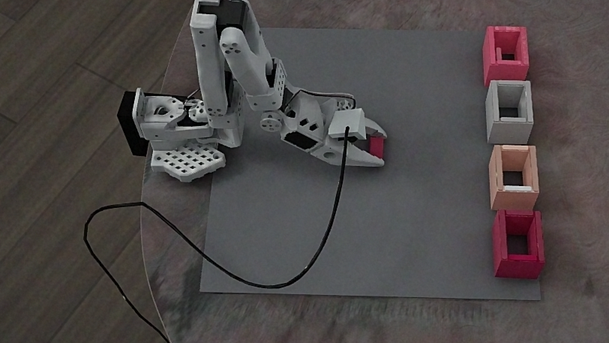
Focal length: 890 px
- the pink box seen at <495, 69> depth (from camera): 43.5 in
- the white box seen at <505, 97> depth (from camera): 43.3 in
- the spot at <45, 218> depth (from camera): 75.7 in
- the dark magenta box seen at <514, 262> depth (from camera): 38.1 in
